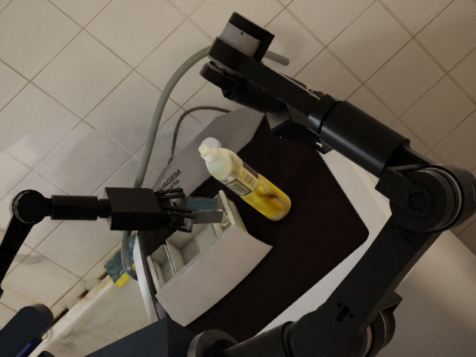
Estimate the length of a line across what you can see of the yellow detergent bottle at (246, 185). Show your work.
Physical size: about 5.4 cm
Opposite edges: (239, 196), (257, 172)
Apparent size = sqrt((257 - 239)^2 + (196 - 172)^2) = 30 px
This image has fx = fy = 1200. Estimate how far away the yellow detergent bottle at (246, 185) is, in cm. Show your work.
Distance = focal length * physical size / apparent size = 1200 * 5.4 / 30 = 216.0 cm
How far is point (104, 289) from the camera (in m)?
2.728
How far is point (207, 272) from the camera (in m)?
2.251
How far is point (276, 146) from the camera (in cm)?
238.6
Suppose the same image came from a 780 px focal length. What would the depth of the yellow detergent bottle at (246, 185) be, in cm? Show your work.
Distance = focal length * physical size / apparent size = 780 * 5.4 / 30 = 140.4 cm
